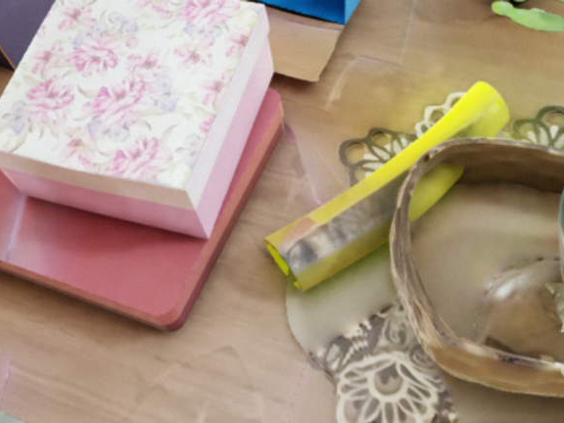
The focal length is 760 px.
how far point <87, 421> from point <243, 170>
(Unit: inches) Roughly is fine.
9
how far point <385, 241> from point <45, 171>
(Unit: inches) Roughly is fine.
11
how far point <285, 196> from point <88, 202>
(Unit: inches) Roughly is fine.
7
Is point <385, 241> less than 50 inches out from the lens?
yes
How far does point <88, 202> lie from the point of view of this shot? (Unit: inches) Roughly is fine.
24
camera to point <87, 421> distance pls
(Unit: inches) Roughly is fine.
24
